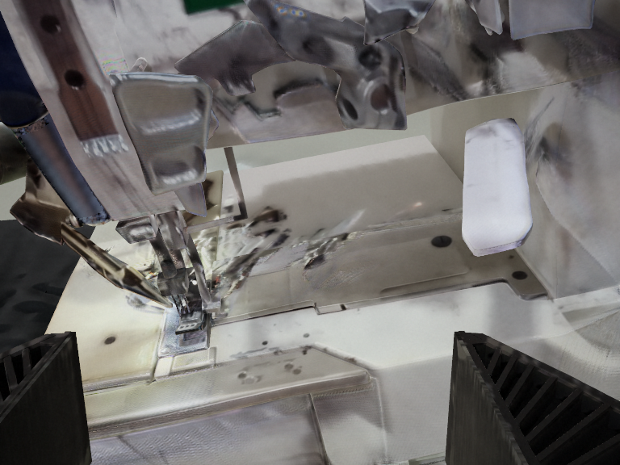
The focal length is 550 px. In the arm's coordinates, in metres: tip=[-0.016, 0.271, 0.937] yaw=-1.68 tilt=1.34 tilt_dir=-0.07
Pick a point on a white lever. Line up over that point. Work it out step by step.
White lever: pixel (492, 224)
Spot straight below the gripper: below the picture
Offset right in the picture ≈ 0.061 m
Offset up in the picture ≈ 0.074 m
Picture right, in the arm's axes = (cos(yaw), sin(yaw)) = (cos(-1.68), sin(-1.68)) = (-0.109, -0.994)
Picture up, in the arm's axes = (-sin(yaw), cos(yaw)) = (0.994, -0.109)
Move = offset right × picture right + offset up × picture up = 0.061 × (-0.109, -0.994) + 0.074 × (0.994, -0.109) = (0.067, -0.069) m
Goal = tip + move = (-0.016, 0.271) + (0.067, -0.069) = (0.051, 0.202) m
Length of the move = √(0.067² + (-0.069)²) = 0.096 m
Lined up already (within 0.02 m)? 0.096 ≥ 0.02, so no
